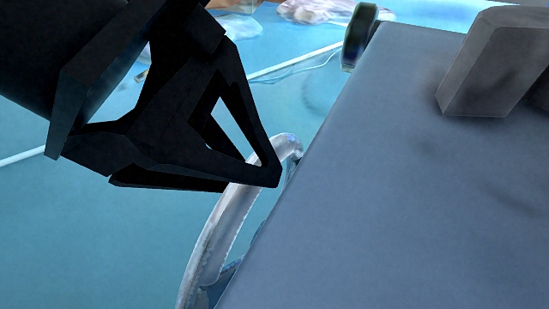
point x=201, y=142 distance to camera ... 94 mm
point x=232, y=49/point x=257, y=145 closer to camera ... point x=232, y=49
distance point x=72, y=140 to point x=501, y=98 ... 173 mm
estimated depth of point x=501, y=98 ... 106 mm
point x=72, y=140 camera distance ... 90 mm
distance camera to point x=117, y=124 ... 81 mm
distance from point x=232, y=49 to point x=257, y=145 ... 50 mm
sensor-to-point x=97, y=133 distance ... 87 mm
